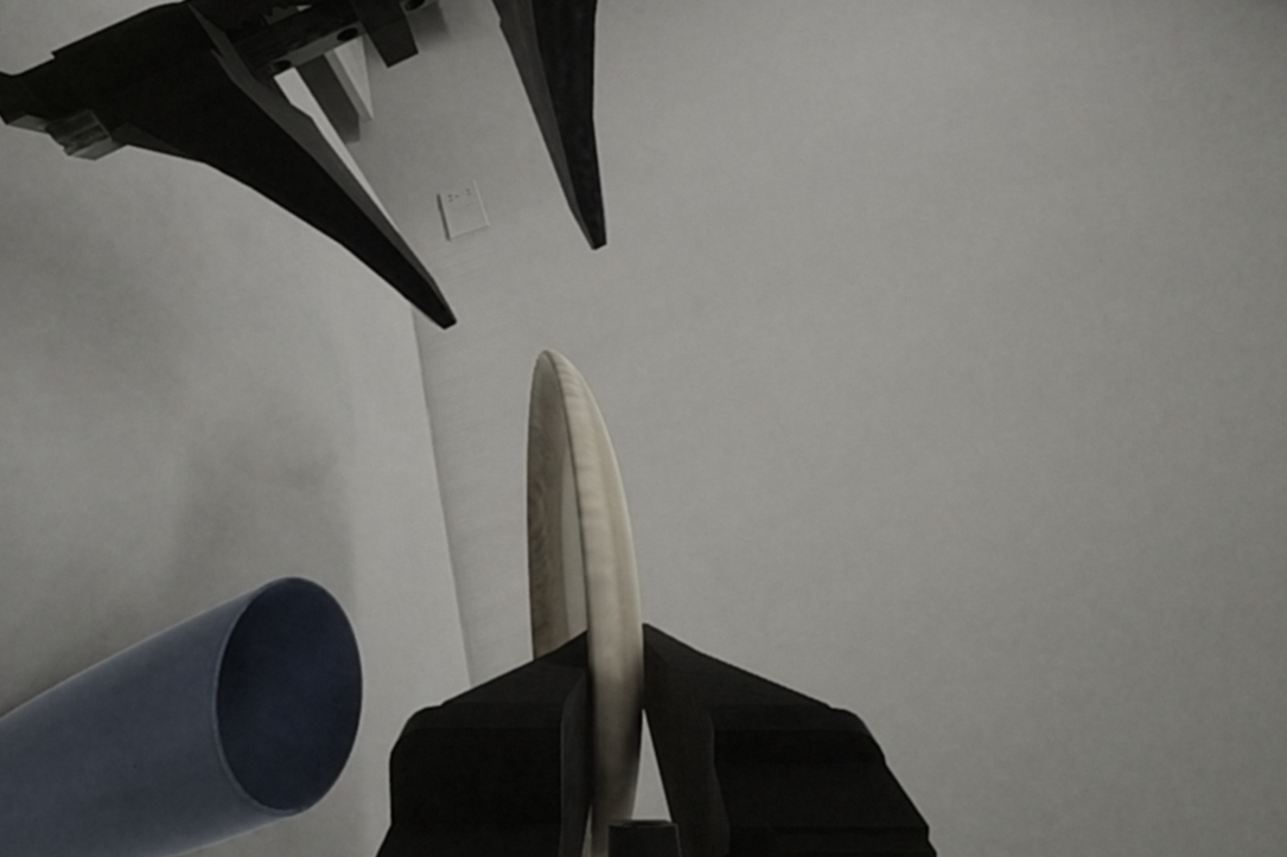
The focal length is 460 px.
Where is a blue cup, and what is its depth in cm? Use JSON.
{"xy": [191, 698], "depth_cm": 13.7}
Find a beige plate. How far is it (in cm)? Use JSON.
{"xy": [565, 541], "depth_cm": 25.8}
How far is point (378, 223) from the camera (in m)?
0.14
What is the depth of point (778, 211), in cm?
89.9
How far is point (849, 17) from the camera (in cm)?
125.2
